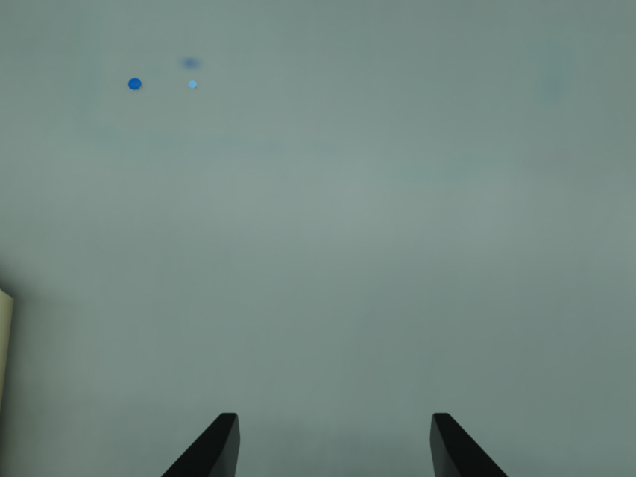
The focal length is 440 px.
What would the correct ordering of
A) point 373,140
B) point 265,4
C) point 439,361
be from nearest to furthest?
point 439,361 < point 373,140 < point 265,4

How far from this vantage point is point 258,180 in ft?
0.81

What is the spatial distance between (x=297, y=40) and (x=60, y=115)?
14.9 cm

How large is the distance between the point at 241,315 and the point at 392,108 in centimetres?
14.0

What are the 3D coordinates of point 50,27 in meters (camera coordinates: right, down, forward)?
(-0.166, -0.130, 0.282)

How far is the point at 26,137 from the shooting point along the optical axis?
0.27 metres

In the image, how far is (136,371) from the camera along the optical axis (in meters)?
0.24

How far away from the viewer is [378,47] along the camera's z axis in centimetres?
24.8

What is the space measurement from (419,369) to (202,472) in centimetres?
15.1

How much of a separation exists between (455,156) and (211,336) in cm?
16.3

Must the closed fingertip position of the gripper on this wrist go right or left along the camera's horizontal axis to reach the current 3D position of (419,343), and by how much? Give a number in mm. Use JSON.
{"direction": "right", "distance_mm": 47}

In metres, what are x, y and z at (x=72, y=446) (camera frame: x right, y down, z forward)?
(-0.132, 0.112, 0.244)

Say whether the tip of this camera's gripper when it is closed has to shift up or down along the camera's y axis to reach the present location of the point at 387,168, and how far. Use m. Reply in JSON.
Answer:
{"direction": "up", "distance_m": 0.088}

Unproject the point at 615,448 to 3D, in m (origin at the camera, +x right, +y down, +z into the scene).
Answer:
(0.141, 0.099, 0.204)

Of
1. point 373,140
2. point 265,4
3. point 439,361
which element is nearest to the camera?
point 439,361

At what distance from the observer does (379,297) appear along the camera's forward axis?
0.754 ft

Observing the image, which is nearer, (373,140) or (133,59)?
(373,140)

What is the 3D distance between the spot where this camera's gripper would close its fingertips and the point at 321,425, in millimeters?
118

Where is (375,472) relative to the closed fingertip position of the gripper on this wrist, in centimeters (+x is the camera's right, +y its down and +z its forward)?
(2.4, 6.6, 10.2)

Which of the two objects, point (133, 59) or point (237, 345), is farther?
point (133, 59)

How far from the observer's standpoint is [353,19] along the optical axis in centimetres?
25.3

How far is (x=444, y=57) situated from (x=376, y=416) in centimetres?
19.5

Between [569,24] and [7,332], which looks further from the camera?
[7,332]

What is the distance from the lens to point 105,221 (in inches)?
10.18

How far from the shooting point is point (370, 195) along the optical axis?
0.780 ft

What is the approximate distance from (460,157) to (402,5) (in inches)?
3.73

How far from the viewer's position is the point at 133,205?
25.7 cm
